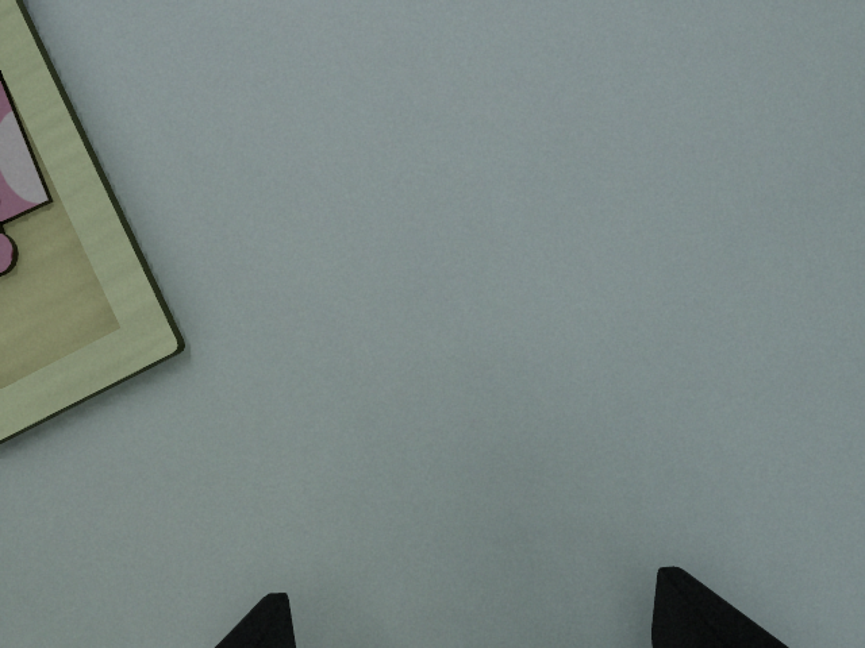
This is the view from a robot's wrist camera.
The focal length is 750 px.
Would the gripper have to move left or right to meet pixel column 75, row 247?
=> Left
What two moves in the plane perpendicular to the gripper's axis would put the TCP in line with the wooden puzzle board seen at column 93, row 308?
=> Left: 0.072 metres, then up: 0.026 metres
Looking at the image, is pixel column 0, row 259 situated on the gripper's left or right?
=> Left
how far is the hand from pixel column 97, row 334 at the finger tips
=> 0.090 metres
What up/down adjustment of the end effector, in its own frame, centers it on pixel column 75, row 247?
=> Up: 0.036 metres
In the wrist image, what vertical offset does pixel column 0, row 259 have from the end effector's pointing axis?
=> Up: 0.035 metres
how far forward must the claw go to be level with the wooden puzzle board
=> 0.054 metres
